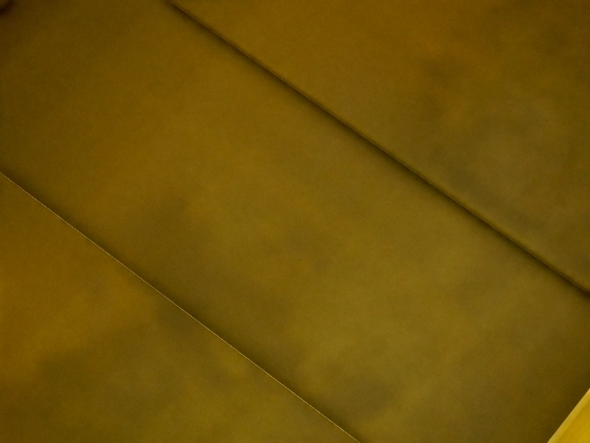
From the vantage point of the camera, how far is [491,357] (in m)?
0.831

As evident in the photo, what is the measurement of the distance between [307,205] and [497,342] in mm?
93

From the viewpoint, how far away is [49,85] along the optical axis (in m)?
0.891

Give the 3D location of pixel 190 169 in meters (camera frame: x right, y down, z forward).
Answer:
(-0.041, -0.020, 0.871)

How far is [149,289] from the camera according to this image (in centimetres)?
84.3

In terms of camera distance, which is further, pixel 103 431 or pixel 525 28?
pixel 525 28

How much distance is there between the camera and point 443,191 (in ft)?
2.822

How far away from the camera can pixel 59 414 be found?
82.1 cm

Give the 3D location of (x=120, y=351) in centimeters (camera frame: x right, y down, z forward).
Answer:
(-6.5, 4.9, 83.2)

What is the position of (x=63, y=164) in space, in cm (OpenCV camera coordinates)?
(-9.1, -2.3, 87.4)

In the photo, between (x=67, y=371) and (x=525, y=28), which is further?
(x=525, y=28)

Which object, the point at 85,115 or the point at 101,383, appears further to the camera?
the point at 85,115

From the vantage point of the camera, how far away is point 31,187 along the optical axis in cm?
87.0

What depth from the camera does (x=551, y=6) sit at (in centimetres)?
89.6

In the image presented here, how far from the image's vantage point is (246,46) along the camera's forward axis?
0.891m

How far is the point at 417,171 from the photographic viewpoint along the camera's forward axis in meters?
0.864

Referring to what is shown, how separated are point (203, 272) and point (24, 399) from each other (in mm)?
85

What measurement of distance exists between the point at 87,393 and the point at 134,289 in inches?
1.79

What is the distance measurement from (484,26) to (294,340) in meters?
0.156

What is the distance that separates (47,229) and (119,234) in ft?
0.092

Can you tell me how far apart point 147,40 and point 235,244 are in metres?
0.100
